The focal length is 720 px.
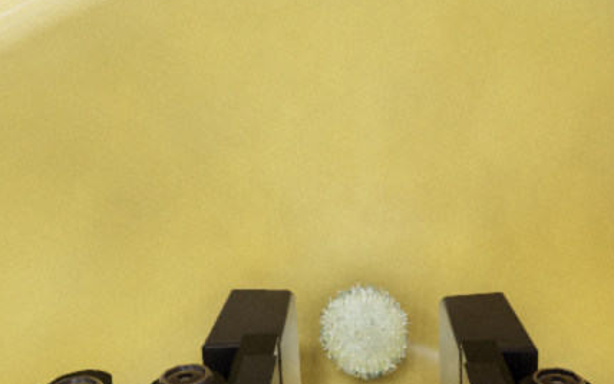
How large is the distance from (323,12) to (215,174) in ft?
0.085

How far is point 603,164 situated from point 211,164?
0.048m

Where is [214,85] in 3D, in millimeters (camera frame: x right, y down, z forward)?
(-11, -12, 84)

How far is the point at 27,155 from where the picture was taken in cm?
7.5

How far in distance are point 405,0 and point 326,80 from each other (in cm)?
1.4

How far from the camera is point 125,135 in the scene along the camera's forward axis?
8.2 cm

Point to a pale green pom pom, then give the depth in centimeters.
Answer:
[363,331], 10.5 centimeters

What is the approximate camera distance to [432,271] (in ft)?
0.368

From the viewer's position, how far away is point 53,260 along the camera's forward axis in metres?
0.085

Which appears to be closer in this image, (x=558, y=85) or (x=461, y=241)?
(x=558, y=85)

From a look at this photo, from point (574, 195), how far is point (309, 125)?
1.37 inches

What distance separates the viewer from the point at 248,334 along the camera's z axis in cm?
7.9

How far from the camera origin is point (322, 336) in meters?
0.111

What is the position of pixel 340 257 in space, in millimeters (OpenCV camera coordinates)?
(5, 10, 113)

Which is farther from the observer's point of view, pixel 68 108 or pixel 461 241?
pixel 461 241

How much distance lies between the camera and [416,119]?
91 millimetres

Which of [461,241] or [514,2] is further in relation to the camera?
[461,241]

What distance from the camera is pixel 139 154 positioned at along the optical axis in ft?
0.279
